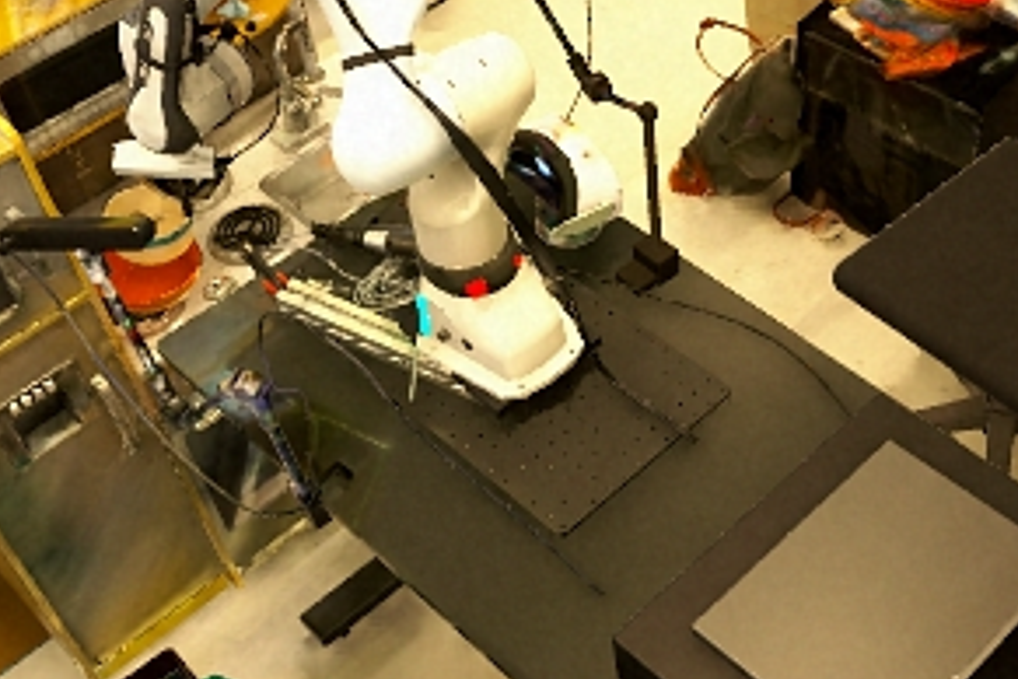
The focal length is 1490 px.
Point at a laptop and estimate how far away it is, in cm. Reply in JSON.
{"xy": [823, 642], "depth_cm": 152.0}
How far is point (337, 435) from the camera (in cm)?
187.4
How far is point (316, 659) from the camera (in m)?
2.472
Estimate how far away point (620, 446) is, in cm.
181.9
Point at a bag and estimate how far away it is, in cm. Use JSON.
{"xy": [739, 159], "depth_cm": 291.1}
